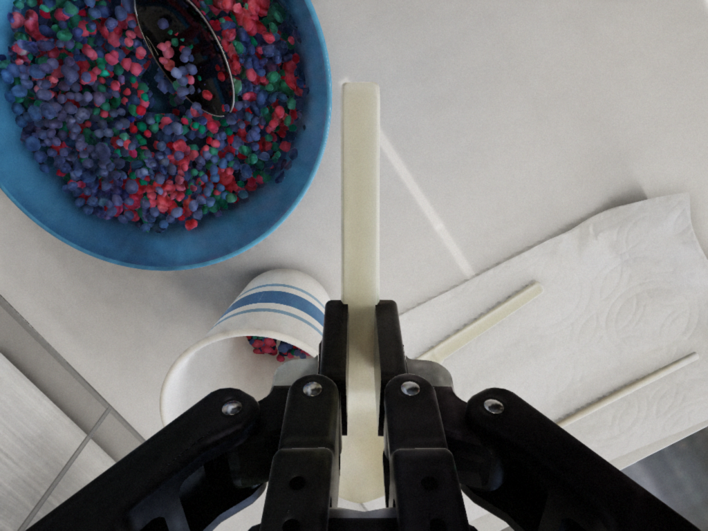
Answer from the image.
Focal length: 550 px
distance camera the spot at pixel (269, 429)
(1) 127 millimetres
(2) 31 millimetres
(3) 16 millimetres
(4) 63 millimetres
Answer: 1
distance camera the spot at pixel (598, 339)
(1) 104 millimetres
(2) 366 millimetres
(3) 195 millimetres
Answer: 2
distance camera the spot at pixel (559, 233)
(1) 744 millimetres
(2) 343 millimetres
Answer: 2
distance camera the spot at pixel (177, 393)
(1) 1186 millimetres
(2) 126 millimetres
(3) 266 millimetres
(4) 562 millimetres
Answer: 3
distance camera the spot at pixel (116, 267)
(1) 749 millimetres
(2) 352 millimetres
Answer: 2
distance camera the spot at pixel (624, 128)
(1) 321 millimetres
(2) 199 millimetres
Answer: 1
camera to the spot at pixel (243, 52) distance pls
(1) 29 millimetres
(2) 271 millimetres
(3) 129 millimetres
(4) 62 millimetres
Answer: 2
